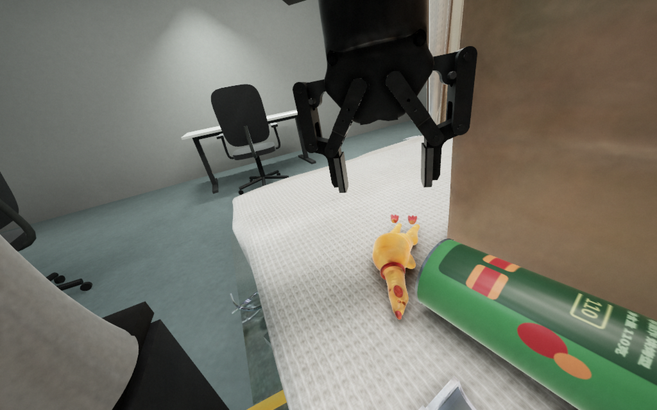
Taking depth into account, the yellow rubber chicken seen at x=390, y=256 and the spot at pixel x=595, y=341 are 149 millimetres apart.
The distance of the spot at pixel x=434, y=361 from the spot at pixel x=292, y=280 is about 167 millimetres.
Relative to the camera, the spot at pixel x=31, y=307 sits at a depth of 152 millimetres.
